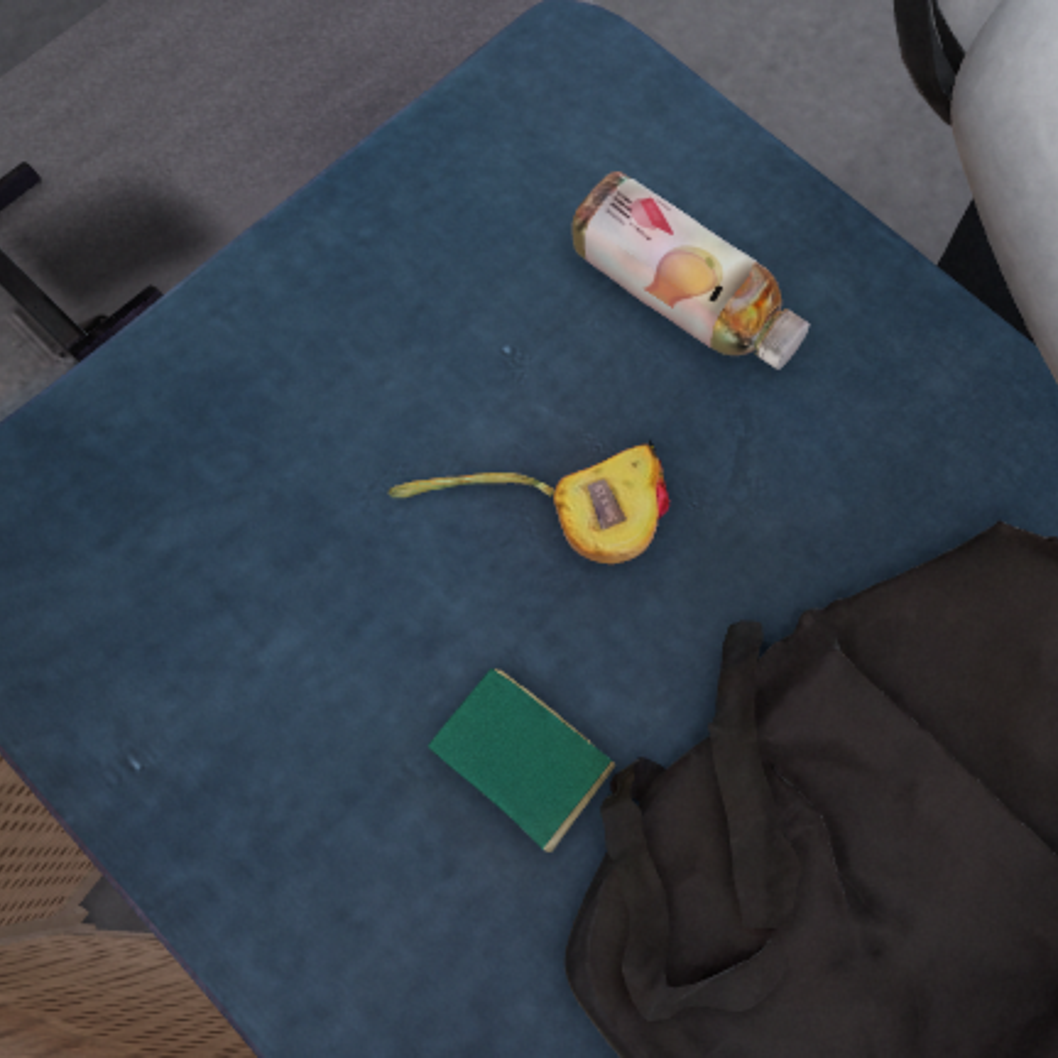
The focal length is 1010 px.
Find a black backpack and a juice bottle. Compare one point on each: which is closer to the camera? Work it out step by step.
Black backpack: at (897, 811), depth ≈ 63.2 cm
Juice bottle: at (701, 297), depth ≈ 69.8 cm
Comparison: 63.2 < 69.8
Closer: black backpack
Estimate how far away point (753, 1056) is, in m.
0.590
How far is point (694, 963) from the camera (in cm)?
60.7
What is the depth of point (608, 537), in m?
0.672
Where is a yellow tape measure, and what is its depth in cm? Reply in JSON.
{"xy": [589, 515], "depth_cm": 67.6}
